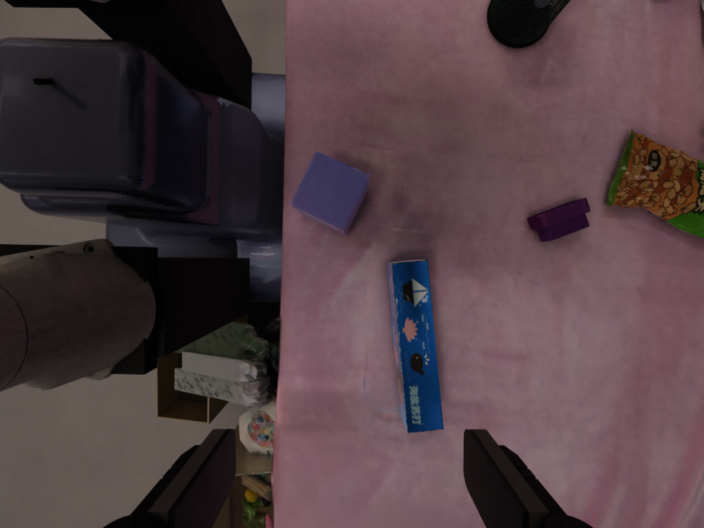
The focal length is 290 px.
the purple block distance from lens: 0.373 m
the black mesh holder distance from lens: 0.393 m
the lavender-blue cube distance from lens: 0.333 m
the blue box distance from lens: 0.352 m
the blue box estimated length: 0.209 m
